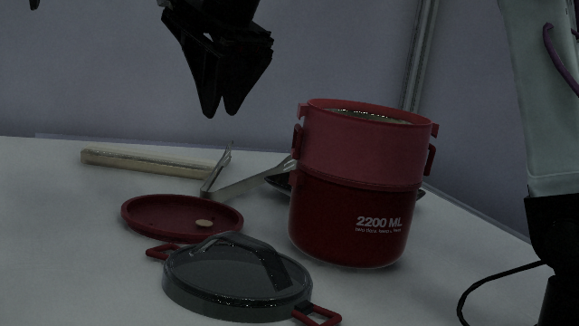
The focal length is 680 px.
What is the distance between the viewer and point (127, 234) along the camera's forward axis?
763mm

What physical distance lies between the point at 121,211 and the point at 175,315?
0.767 feet

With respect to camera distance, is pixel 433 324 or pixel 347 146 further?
pixel 347 146

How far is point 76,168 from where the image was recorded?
98.7 cm

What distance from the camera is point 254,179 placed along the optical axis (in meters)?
1.002

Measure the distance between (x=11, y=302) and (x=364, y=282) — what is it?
352 mm

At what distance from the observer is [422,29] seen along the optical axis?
4.384 feet

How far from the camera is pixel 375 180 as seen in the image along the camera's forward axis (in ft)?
2.371

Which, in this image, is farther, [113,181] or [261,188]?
[261,188]

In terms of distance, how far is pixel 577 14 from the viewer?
56.4 cm

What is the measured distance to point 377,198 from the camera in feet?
2.396

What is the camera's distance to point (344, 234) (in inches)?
29.07

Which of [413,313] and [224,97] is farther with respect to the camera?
[224,97]

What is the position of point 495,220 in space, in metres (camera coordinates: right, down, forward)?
(0.349, 0.097, 1.158)

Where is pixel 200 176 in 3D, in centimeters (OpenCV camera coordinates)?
(-13.4, 2.0, 102.5)

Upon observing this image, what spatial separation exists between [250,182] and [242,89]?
9.42 inches

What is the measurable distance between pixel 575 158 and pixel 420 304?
225 millimetres

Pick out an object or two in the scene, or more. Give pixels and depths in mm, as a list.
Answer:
- pinkish red lunch box container (374, 149): 715 mm
- grey lunch box lid (229, 292): 605 mm
- beige cutlery case (96, 151): 1013 mm
